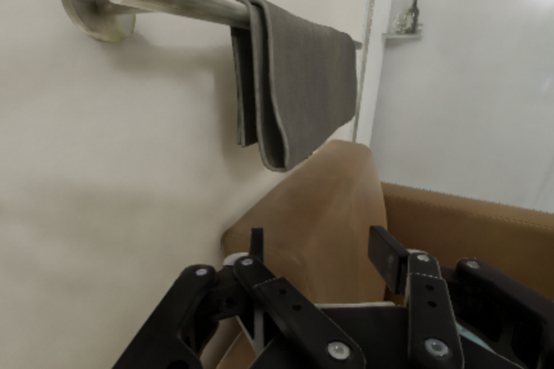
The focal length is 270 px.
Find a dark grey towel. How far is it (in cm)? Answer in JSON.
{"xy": [276, 87], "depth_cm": 25.6}
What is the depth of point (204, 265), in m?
0.113
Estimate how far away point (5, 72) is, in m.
0.156
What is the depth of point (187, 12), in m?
0.173
